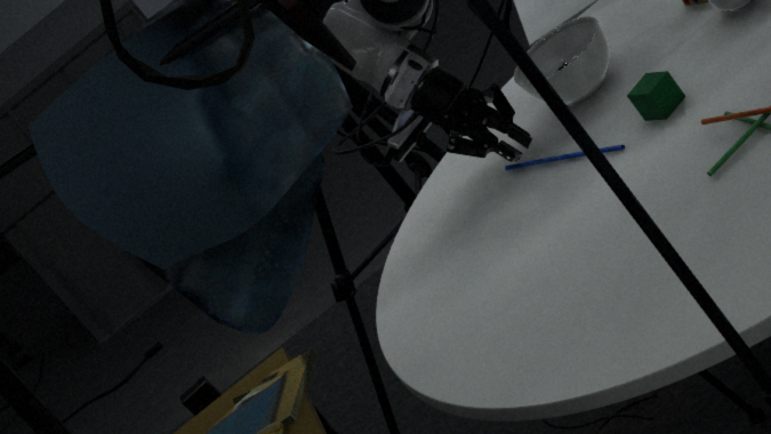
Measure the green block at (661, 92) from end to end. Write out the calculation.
True size ≈ 6.8 cm
Edges: (637, 110), (675, 82)
Apparent size = √((675 − 637)² + (110 − 82)²) = 47 px
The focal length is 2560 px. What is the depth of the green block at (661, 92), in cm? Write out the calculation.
Distance = focal length × true size ÷ apparent size = 2560 × 6.8 ÷ 47 = 370.4 cm
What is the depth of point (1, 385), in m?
3.66
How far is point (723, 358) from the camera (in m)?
3.06
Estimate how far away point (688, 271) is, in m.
2.75
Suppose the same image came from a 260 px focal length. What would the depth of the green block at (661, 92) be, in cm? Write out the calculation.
Distance = focal length × true size ÷ apparent size = 260 × 6.8 ÷ 47 = 37.6 cm
